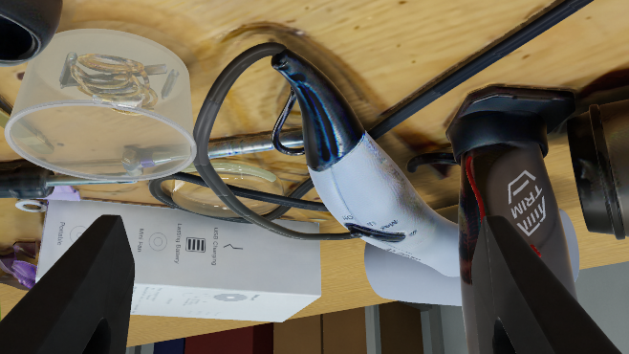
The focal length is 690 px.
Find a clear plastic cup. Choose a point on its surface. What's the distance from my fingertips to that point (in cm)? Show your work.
Where the fingertips would meet: pixel (302, 237), depth ≈ 11.0 cm
Clear plastic cup: pixel (64, 93), depth ≈ 23.3 cm
Forward = object depth - fingertip depth = 23.3 - 11.0 = 12.3 cm
Right of the fingertips ≈ -8.3 cm
Down from the fingertips ≈ -2.7 cm
Distance = √(forward² + right² + down²) = √(12.3² + (-8.3)² + (-2.7)²) = 15.1 cm
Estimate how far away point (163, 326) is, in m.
0.734
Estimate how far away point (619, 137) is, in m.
0.275
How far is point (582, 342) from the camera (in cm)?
7.7
